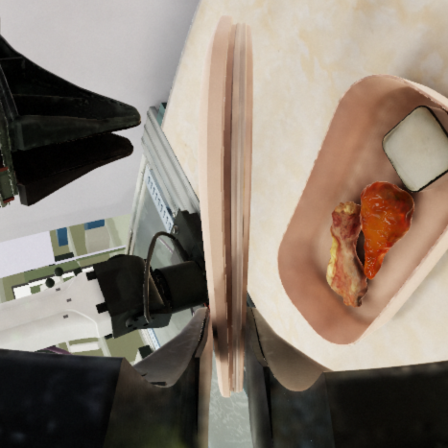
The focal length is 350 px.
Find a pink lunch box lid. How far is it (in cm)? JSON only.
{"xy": [222, 98], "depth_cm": 7.3}
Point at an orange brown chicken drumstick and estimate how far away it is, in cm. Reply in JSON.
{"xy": [380, 221], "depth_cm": 22.0}
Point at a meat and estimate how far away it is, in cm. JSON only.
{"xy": [342, 231], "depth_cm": 25.4}
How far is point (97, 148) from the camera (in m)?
0.21
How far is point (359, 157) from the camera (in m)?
0.24
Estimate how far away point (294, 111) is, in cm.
29.3
